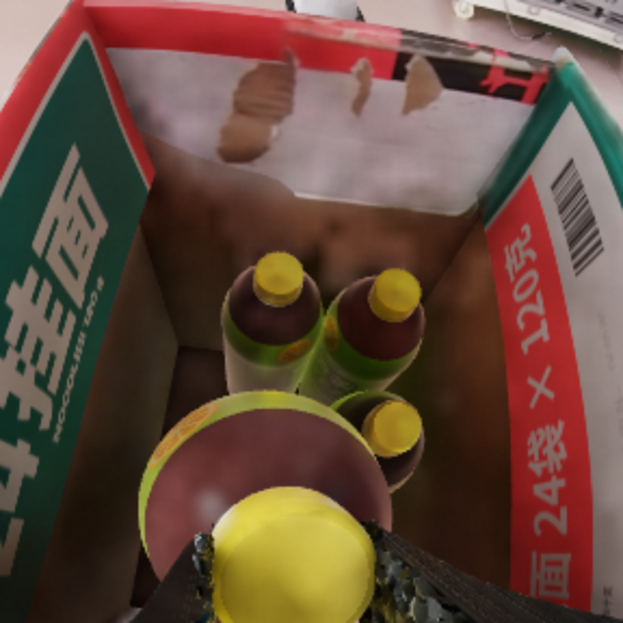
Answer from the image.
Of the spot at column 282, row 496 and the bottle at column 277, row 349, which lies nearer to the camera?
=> The spot at column 282, row 496
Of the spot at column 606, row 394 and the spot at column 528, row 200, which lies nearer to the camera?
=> The spot at column 606, row 394
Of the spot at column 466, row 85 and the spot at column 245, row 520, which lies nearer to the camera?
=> The spot at column 245, row 520
